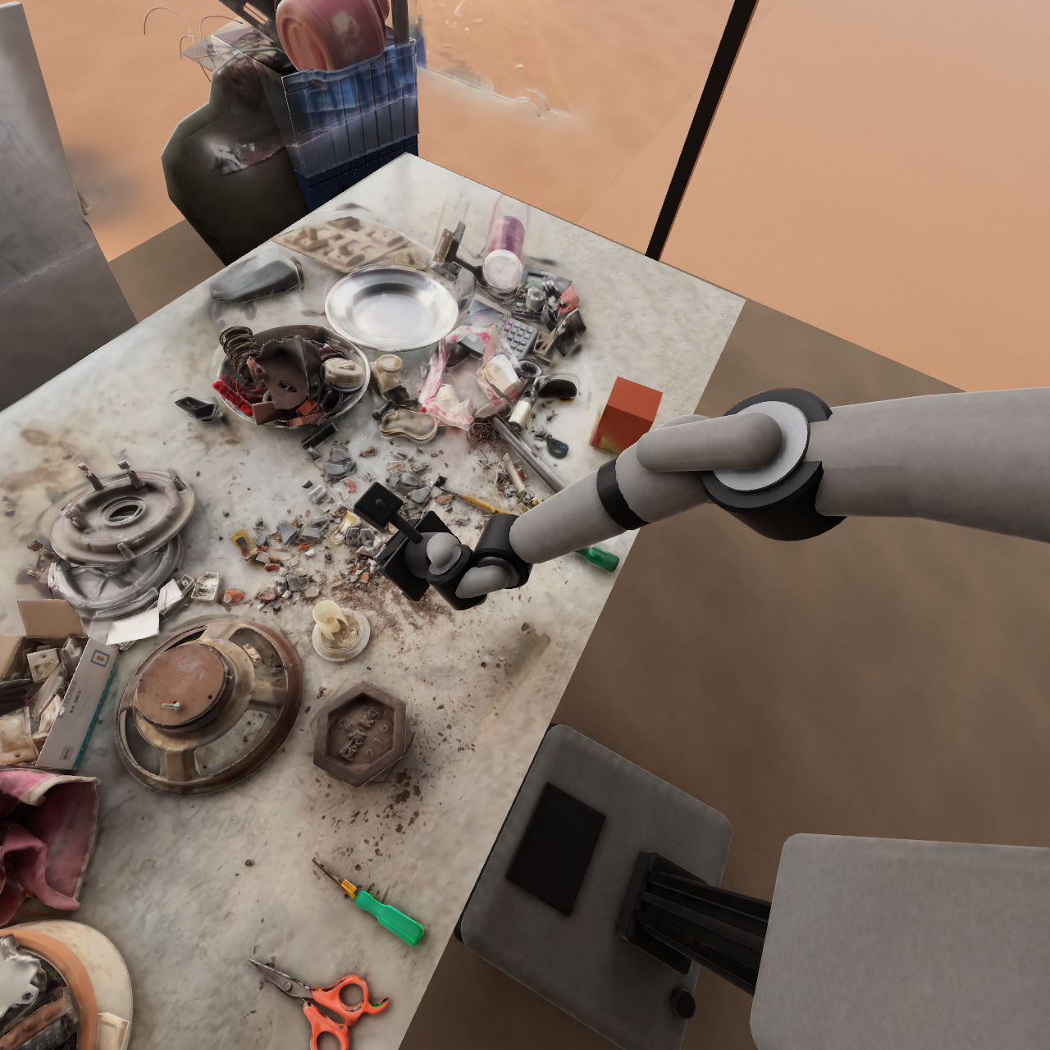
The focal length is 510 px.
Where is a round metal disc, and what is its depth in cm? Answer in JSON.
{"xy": [88, 546], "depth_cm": 65.3}
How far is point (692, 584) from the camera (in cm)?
165.3
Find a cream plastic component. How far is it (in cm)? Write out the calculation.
Location: (359, 629)
Edge pixels: (313, 629), (369, 631)
Size in pixels = √((369 − 313)² + (631 − 629)²) = 56 px
Actual size ≈ 7.3 cm
Distance = focal length × actual size ÷ size in pixels = 510 × 7.3 ÷ 56 = 66.5 cm
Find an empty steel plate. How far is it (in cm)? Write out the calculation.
Location: (378, 311)
Edge pixels: (324, 308), (457, 308)
Size in pixels = 457 − 324 = 133 px
Actual size ≈ 24.5 cm
Distance = focal length × actual size ÷ size in pixels = 510 × 24.5 ÷ 133 = 93.9 cm
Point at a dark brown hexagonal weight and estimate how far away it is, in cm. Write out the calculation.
Location: (359, 737)
Edge pixels: (318, 710), (401, 756)
Size in pixels = √((401 − 318)² + (756 − 710)²) = 95 px
Actual size ≈ 11.2 cm
Distance = focal length × actual size ÷ size in pixels = 510 × 11.2 ÷ 95 = 60.1 cm
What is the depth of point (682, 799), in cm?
116.2
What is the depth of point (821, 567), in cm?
175.3
